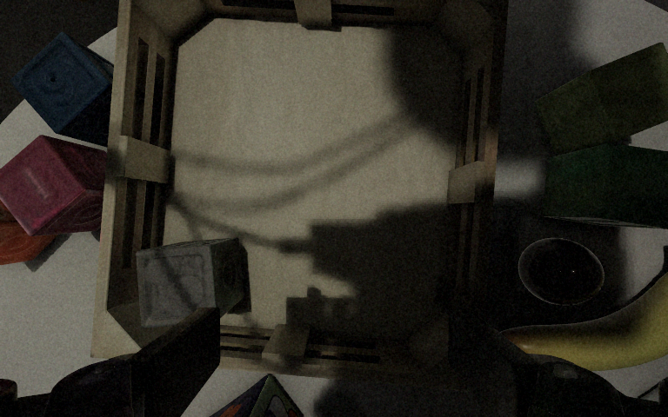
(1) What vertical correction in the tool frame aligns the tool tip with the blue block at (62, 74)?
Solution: Relative to where the jaws point in the wrist view, the blue block at (62, 74) is 14.3 centimetres up.
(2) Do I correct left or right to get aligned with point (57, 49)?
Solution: To center on point (57, 49), the arm must translate left.
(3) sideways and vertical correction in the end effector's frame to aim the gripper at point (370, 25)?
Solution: The alignment correction needed for point (370, 25) in the tool frame is 3.2 centimetres right and 20.7 centimetres up.
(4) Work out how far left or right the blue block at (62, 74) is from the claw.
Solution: The side offset from the fingertips to the blue block at (62, 74) works out to 19.7 centimetres left.
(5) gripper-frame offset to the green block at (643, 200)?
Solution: The three-part move needed to put the fingertips on the green block at (643, 200) is 21.4 centimetres right, 5.1 centimetres up and 7.2 centimetres forward.
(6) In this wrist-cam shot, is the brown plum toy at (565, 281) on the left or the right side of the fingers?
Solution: To bring the tool in line with the brown plum toy at (565, 281), nudge it right.
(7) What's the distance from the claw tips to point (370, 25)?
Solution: Measured from the fingertips, point (370, 25) is 24.5 centimetres away.
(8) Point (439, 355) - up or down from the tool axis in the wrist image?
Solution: For the jaws to point directly at point (439, 355), the camera frame direction is down.
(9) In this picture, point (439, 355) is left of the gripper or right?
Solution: In the photo, point (439, 355) is found to the right of the gripper.
